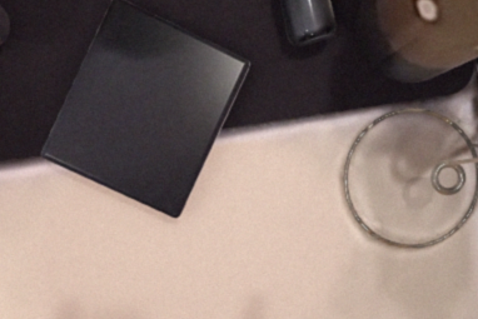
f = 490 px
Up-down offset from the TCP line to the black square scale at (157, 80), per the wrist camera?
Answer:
Up 3.7 centimeters
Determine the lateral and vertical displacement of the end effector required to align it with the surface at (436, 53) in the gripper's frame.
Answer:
Right 9.8 centimeters and up 5.0 centimeters
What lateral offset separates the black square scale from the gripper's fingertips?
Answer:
Left 4.5 centimeters
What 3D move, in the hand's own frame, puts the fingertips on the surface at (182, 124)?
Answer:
Left 3.1 centimeters, up 1.2 centimeters and forward 19.5 centimeters
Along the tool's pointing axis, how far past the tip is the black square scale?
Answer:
19.9 centimeters
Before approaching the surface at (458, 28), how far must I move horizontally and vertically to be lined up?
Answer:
Right 9.4 centimeters and up 5.9 centimeters
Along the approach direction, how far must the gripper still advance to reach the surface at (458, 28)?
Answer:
12.6 centimeters
